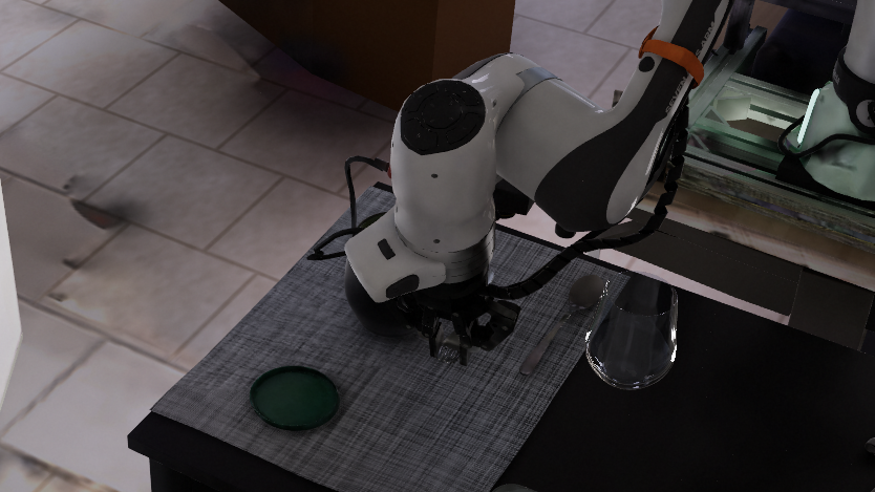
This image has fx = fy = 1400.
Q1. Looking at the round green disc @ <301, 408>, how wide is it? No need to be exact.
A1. 0.1 m

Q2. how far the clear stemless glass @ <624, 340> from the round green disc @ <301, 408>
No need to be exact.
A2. 0.3 m

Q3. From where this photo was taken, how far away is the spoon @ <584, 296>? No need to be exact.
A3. 1.5 m

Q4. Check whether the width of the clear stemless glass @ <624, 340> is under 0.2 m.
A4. Yes

